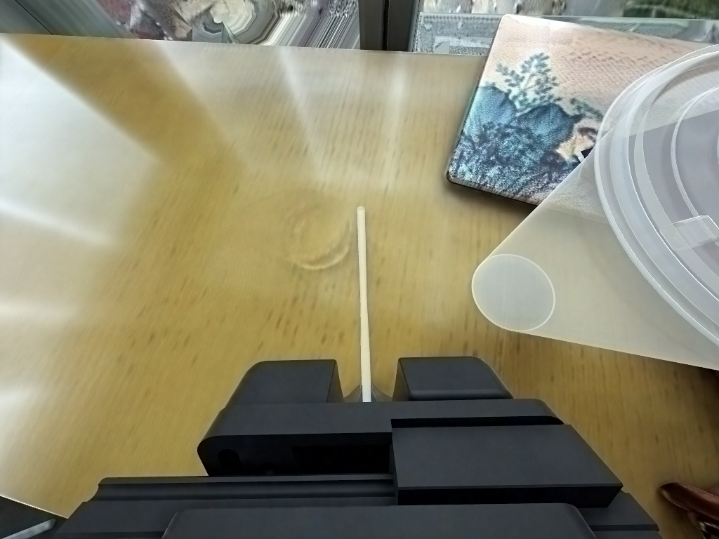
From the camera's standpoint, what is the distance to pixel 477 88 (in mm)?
204

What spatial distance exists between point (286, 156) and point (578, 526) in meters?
0.253

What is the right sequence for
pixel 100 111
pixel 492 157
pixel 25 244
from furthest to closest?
pixel 100 111 > pixel 25 244 > pixel 492 157

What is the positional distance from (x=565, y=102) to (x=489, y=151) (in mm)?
84

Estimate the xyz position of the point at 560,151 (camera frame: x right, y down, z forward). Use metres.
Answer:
(0.165, -0.097, 0.177)

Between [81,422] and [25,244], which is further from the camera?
[25,244]

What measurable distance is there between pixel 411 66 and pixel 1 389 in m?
0.465

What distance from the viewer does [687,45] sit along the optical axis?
0.195 metres

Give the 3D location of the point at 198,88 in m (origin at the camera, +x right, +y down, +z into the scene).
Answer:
(-0.185, -0.208, 0.247)

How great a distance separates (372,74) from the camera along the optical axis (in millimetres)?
237

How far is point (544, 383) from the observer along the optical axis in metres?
0.145

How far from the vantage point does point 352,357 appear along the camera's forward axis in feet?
0.516

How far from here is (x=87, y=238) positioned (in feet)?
0.656

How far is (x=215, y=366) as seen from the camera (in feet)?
0.529

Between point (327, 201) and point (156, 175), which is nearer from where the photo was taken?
point (327, 201)

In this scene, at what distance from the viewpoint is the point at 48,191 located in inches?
8.60

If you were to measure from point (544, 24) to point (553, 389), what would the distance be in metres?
0.335
